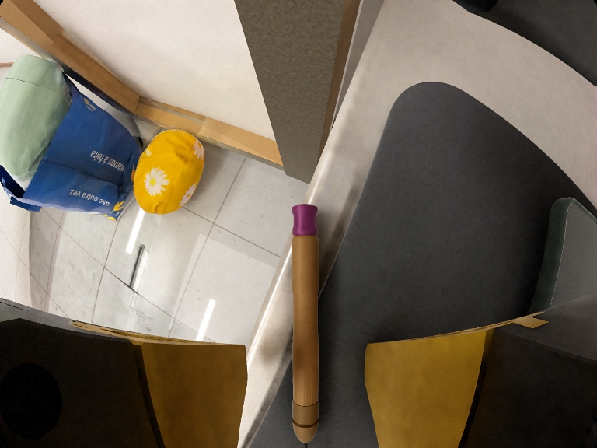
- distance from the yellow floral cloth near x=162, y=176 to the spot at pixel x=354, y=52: 50.0 cm
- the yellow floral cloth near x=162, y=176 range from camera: 55.6 cm
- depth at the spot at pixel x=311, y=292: 7.0 cm
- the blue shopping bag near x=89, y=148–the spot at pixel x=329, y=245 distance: 63.9 cm
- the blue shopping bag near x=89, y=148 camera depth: 43.8 cm
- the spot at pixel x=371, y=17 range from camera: 25.6 cm
